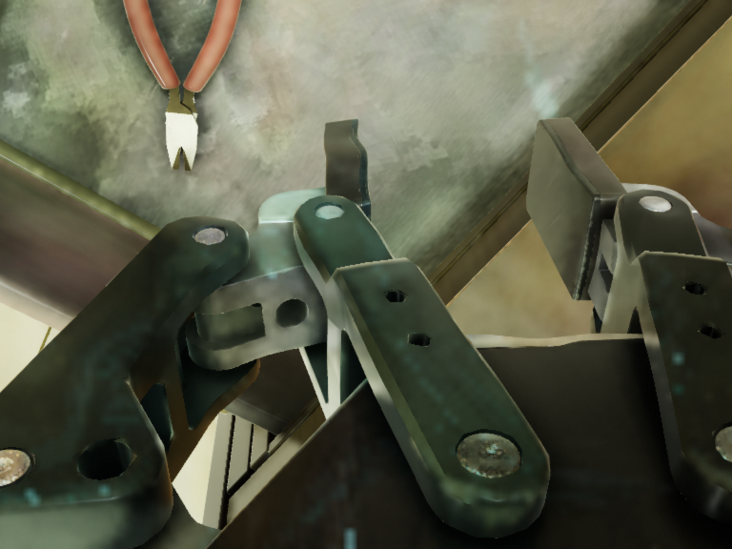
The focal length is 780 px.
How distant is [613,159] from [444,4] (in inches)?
5.47

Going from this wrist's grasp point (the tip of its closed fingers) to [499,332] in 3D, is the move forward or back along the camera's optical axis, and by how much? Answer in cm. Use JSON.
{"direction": "forward", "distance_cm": 7.7}

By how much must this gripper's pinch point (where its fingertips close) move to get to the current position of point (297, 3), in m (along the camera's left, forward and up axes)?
(0.046, 0.158, 0.089)

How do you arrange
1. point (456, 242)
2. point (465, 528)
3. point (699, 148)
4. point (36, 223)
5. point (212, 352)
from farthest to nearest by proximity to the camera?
point (456, 242) > point (36, 223) > point (699, 148) > point (212, 352) > point (465, 528)

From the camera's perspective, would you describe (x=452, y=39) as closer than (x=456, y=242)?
Yes

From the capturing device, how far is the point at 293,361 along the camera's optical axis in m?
0.385

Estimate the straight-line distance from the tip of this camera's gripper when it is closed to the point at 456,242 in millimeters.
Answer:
231

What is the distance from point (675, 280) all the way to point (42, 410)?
0.078 meters

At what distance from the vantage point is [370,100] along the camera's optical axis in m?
0.354

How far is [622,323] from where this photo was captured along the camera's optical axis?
113 millimetres

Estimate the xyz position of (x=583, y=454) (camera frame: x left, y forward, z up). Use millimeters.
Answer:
(-23, 84, -19)

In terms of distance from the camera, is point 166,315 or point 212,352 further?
point 212,352

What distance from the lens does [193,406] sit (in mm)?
119

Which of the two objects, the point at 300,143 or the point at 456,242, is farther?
the point at 456,242

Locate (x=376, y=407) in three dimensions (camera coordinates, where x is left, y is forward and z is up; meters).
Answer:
(-0.001, 0.091, -0.015)

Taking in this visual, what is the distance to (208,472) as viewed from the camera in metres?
1.039

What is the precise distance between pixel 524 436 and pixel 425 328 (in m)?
0.019

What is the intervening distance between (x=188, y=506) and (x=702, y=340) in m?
0.962

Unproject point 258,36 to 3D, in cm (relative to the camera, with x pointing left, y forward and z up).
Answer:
(4.6, 33.6, 10.2)

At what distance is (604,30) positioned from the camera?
0.341 meters

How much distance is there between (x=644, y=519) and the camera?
77mm

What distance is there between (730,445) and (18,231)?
1.021 feet

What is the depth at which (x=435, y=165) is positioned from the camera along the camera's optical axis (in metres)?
0.374

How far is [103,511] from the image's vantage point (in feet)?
0.250

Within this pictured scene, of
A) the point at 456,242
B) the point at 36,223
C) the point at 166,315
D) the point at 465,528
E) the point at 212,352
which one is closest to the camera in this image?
the point at 465,528

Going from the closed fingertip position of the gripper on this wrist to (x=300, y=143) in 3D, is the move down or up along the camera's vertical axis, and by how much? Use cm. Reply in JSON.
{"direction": "up", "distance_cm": 3.7}
